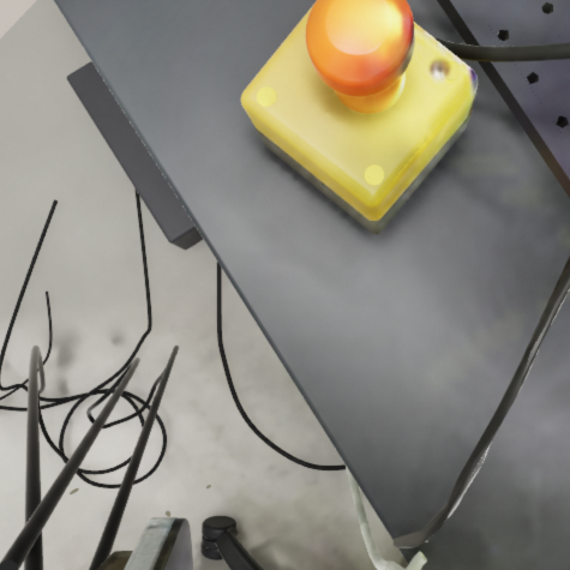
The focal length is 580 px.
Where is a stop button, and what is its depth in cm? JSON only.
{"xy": [363, 94], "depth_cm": 20.5}
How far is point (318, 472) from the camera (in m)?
1.049
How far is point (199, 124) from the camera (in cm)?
28.5
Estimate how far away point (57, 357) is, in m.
1.072
